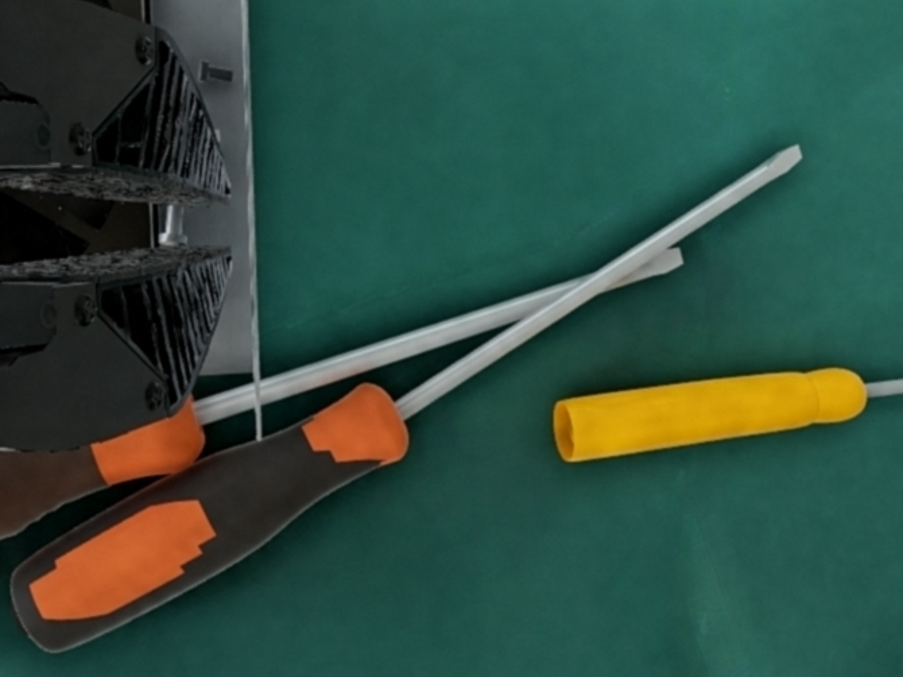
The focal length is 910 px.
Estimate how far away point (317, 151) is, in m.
0.254
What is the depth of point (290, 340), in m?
0.255
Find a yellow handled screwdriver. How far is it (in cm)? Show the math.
Pixel: (692, 424)
Edges: (778, 373), (786, 428)
Apparent size = sqrt((786 - 778)^2 + (428 - 373)^2) = 56 px
Physical size ≈ 1.7 cm
Distance from the camera = focal length * physical size / apparent size = 910 * 1.7 / 56 = 27.6 cm
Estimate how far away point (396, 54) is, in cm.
25.9
